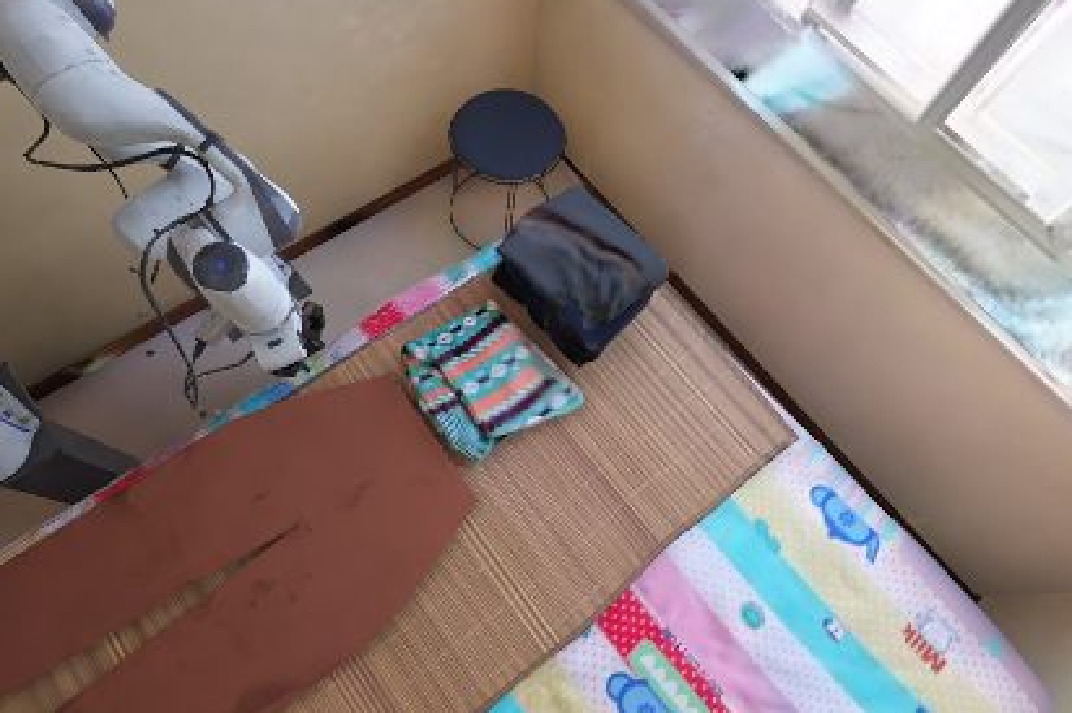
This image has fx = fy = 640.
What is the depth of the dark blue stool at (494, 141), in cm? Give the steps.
Physical size ≈ 33.1 cm
Edge pixels: (447, 139), (561, 146)
Size in pixels = √((561 − 447)² + (146 − 139)²) = 114 px
Depth = focal length × physical size / size in pixels = 640 × 33.1 / 114 = 185.8 cm
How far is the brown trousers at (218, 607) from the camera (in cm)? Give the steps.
Physical size ≈ 52.0 cm
Edge pixels: (136, 479), (282, 707)
Size in pixels = √((282 − 136)² + (707 − 479)²) = 271 px
Depth = focal length × physical size / size in pixels = 640 × 52.0 / 271 = 122.8 cm
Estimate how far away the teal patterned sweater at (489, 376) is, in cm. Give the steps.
Physical size ≈ 28.4 cm
Edge pixels: (424, 413), (540, 348)
Size in pixels = √((540 − 424)² + (413 − 348)²) = 133 px
Depth = focal length × physical size / size in pixels = 640 × 28.4 / 133 = 136.7 cm
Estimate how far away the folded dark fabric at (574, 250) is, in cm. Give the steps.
Physical size ≈ 30.6 cm
Edge pixels: (531, 209), (631, 304)
Size in pixels = √((631 − 531)² + (304 − 209)²) = 138 px
Depth = focal length × physical size / size in pixels = 640 × 30.6 / 138 = 141.9 cm
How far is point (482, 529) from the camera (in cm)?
130.6
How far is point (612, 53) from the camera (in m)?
1.788
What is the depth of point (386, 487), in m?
1.307
